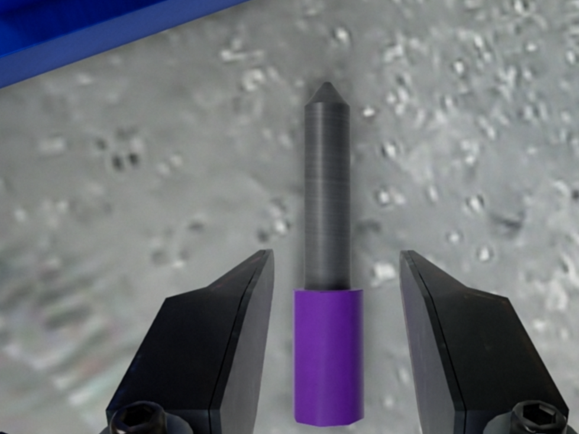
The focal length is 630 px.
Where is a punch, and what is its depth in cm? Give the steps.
Position in the image: (329, 282)
Endpoints: (328, 82), (328, 426)
Size in the image = 426 - 82 = 344 px
Real size: about 8.4 cm
Distance = focal length * real size / size in the image = 630 * 8.4 / 344 = 15.4 cm
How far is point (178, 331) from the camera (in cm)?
8.3
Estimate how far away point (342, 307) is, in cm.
15.1
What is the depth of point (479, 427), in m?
0.069
